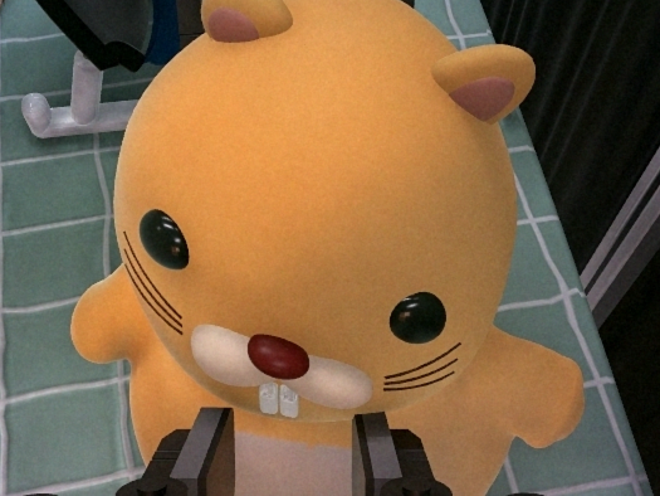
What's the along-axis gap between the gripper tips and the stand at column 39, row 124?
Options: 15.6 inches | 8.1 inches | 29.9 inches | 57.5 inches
8.1 inches
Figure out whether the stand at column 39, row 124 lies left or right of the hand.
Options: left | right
left
